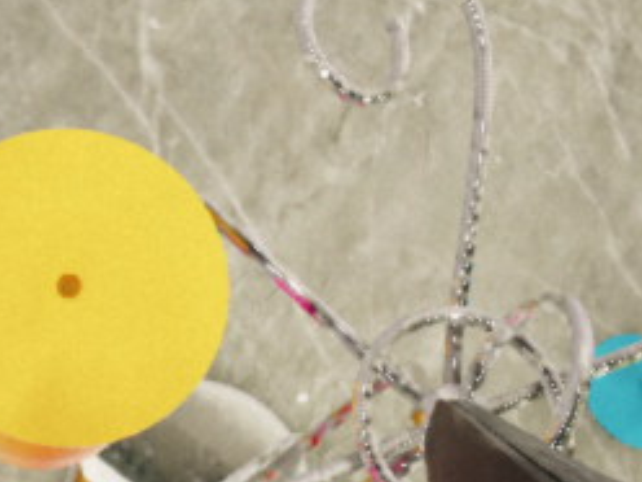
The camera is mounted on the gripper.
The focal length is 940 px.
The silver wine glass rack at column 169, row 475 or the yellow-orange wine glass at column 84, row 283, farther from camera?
the silver wine glass rack
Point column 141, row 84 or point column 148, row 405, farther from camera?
point column 141, row 84
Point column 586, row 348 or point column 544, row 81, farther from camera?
point column 544, row 81
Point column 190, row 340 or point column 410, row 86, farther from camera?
point column 410, row 86
